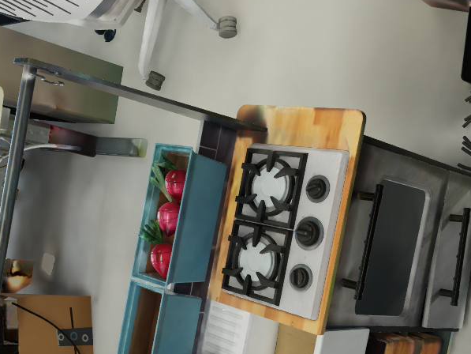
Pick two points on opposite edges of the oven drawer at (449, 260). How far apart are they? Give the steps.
Actual size ~ 33.2 cm
Edge pixels: (440, 327), (462, 174)
Apparent size = sqrt((462 - 440)**2 + (327 - 174)**2) = 155 px
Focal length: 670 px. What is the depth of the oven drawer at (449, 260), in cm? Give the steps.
Distance = focal length * actual size / apparent size = 670 * 33.2 / 155 = 143.5 cm
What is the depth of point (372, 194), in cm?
117.0
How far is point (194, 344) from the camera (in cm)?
136.2
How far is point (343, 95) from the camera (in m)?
1.834
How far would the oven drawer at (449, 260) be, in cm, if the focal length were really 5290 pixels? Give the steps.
Distance = focal length * actual size / apparent size = 5290 * 33.2 / 155 = 1133.1 cm
